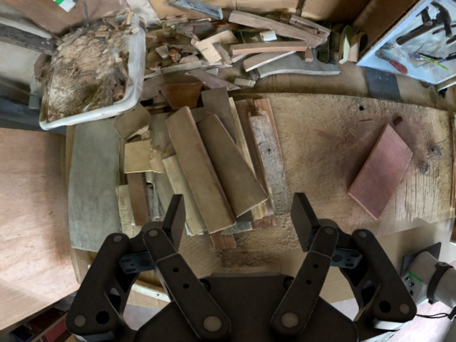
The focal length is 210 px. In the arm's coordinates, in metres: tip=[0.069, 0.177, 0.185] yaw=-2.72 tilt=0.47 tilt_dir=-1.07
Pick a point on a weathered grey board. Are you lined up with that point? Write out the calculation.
Weathered grey board: pixel (266, 133)
Where the gripper would land: (237, 182)
Offset right in the image ≈ 0.066 m
Offset up in the image ≈ 0.106 m
Image right, in the arm's axes = (cos(yaw), sin(yaw)) = (cos(-2.72), sin(-2.72)) = (-0.912, -0.409)
Image up, in the arm's axes = (-sin(yaw), cos(yaw)) = (0.409, -0.912)
Move = offset right × image right + offset up × image up = 0.066 × (-0.912, -0.409) + 0.106 × (0.409, -0.912) = (-0.017, -0.124) m
New position = tip + move = (0.069, 0.177) + (-0.017, -0.124) = (0.052, 0.053) m
Distance to move = √((-0.017)² + (-0.124)²) = 0.125 m
Lined up (within 0.02 m)? 0.125 ≥ 0.02, so no
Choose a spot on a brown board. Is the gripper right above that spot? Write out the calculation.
Brown board: pixel (209, 190)
Where the gripper would land: (237, 182)
Offset right in the image ≈ -0.053 m
Offset up in the image ≈ -0.017 m
Image right, in the arm's axes = (cos(yaw), sin(yaw)) = (cos(-2.72), sin(-2.72)) = (-0.912, -0.409)
Image up, in the arm's axes = (-sin(yaw), cos(yaw)) = (0.409, -0.912)
Move = offset right × image right + offset up × image up = -0.053 × (-0.912, -0.409) + (-0.017) × (0.409, -0.912) = (0.041, 0.037) m
New position = tip + move = (0.069, 0.177) + (0.041, 0.037) = (0.110, 0.214) m
Distance to move = √(0.041² + 0.037²) = 0.055 m
Lined up (within 0.02 m)? 0.055 ≥ 0.02, so no
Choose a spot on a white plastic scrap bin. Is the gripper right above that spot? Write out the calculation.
White plastic scrap bin: pixel (138, 92)
Where the gripper would land: (237, 182)
Offset right in the image ≈ -0.219 m
Offset up in the image ≈ 0.198 m
Image right, in the arm's axes = (cos(yaw), sin(yaw)) = (cos(-2.72), sin(-2.72)) = (-0.912, -0.409)
Image up, in the arm's axes = (-sin(yaw), cos(yaw)) = (0.409, -0.912)
Move = offset right × image right + offset up × image up = -0.219 × (-0.912, -0.409) + 0.198 × (0.409, -0.912) = (0.281, -0.091) m
New position = tip + move = (0.069, 0.177) + (0.281, -0.091) = (0.350, 0.086) m
Distance to move = √(0.281² + (-0.091)²) = 0.295 m
Lined up (within 0.02 m)? 0.295 ≥ 0.02, so no
